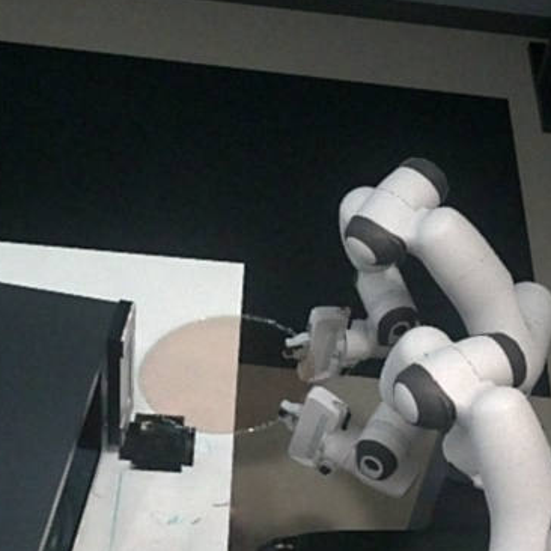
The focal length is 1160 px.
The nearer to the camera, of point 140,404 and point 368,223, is point 368,223.
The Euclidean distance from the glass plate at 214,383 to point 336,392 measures 1.1 m.
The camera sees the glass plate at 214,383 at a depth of 2.4 m.
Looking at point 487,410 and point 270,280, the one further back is point 270,280.
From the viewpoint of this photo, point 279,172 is 4.2 m away.
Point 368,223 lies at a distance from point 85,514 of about 0.7 m.
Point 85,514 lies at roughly 2.1 m from the camera.
